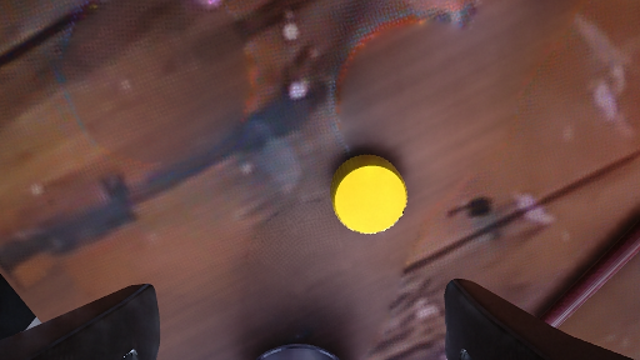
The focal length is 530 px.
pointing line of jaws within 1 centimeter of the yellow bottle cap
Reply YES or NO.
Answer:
NO
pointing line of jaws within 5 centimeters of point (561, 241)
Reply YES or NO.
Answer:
NO
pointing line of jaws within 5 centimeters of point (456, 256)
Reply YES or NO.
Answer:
NO
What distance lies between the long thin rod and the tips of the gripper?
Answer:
About 19 centimeters from the long thin rod.
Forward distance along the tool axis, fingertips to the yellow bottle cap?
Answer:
Approximately 10 centimeters.
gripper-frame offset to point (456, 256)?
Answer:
Measured from the fingertips in gripper coordinates, point (456, 256) lies 7 centimeters right, 6 centimeters down and 12 centimeters forward.
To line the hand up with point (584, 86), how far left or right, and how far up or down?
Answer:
Needs 11 centimeters right and 2 centimeters up to point at point (584, 86).
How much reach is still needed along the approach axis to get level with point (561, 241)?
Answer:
Point (561, 241) is 12 centimeters ahead.
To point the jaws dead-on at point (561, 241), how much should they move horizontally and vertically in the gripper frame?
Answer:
The alignment correction needed for point (561, 241) in the gripper's own frame is 11 centimeters right and 5 centimeters down.
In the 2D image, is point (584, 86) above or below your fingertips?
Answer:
Point (584, 86) appears above the fingertips in the 2D image.
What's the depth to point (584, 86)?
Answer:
Approximately 22 centimeters.
